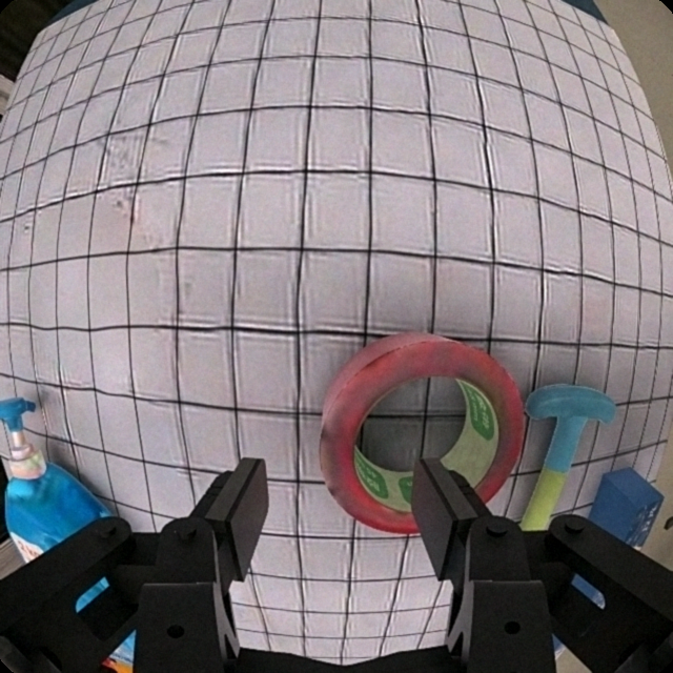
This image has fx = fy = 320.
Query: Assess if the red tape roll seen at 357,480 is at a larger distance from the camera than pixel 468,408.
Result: no
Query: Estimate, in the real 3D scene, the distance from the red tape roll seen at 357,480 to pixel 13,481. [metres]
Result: 0.262 m
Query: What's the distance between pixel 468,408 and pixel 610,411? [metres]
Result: 0.110 m
